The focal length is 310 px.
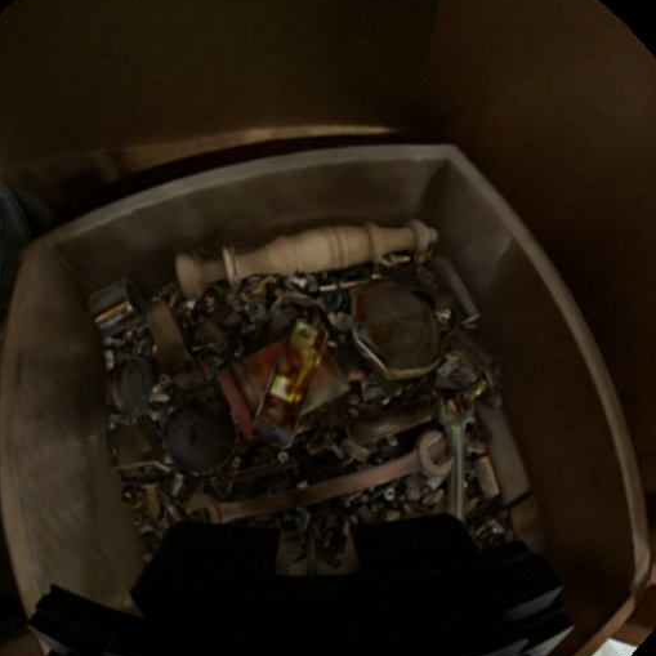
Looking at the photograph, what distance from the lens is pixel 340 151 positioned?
16.9 cm

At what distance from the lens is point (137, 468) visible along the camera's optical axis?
14.9 cm

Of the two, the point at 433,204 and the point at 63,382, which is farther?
the point at 433,204

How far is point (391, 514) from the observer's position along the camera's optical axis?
0.476ft

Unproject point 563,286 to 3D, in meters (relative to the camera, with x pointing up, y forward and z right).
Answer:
(0.024, 0.138, 0.132)

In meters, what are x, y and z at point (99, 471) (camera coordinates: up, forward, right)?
(-0.082, 0.131, -0.131)

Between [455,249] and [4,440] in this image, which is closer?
[4,440]

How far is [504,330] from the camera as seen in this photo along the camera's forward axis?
0.180m

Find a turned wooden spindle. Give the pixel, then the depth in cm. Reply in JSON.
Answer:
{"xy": [348, 242], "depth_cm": 18.3}

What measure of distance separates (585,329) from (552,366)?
0.029 meters

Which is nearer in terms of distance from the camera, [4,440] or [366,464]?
[4,440]

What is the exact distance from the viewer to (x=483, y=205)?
0.548ft

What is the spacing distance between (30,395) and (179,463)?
91 millimetres

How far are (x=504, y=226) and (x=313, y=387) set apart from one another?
14.5cm

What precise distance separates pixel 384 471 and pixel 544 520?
5.25 inches

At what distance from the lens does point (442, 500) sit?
0.158 m

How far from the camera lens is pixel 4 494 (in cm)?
6.4

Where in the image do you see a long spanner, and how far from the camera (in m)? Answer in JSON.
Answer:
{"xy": [299, 495], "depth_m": 0.144}

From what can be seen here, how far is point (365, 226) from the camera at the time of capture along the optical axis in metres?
0.191
